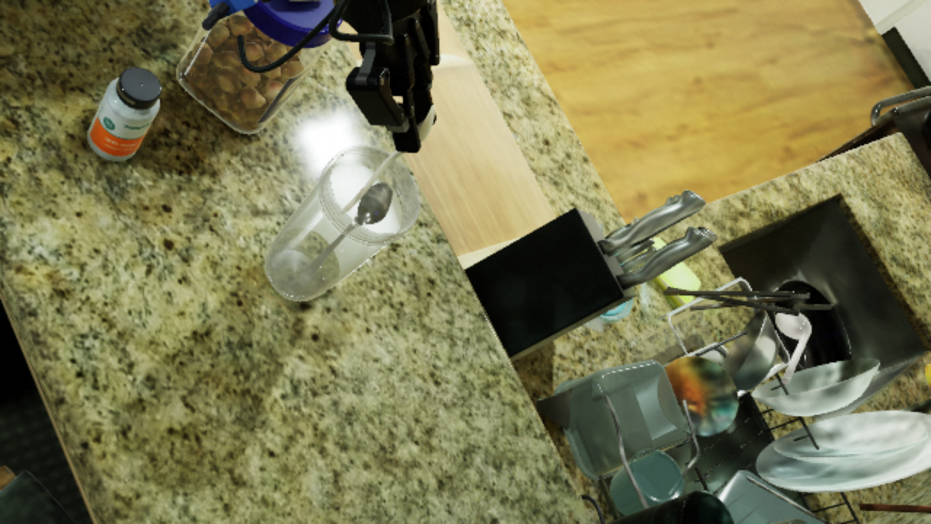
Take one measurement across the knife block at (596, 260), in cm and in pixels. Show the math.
Physical span: about 13.6 cm
Edge pixels: (570, 210), (620, 305)
Span in the image = sqrt((620 - 570)^2 + (305 - 210)^2) = 107 px
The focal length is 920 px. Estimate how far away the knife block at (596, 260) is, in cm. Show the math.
Depth = focal length * physical span / span in the image = 920 * 13.6 / 107 = 116.9 cm
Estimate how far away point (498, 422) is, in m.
1.068
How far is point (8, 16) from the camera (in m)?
0.946
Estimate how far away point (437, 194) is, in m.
1.299
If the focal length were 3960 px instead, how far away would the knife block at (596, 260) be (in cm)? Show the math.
Depth = focal length * physical span / span in the image = 3960 * 13.6 / 107 = 503.3 cm
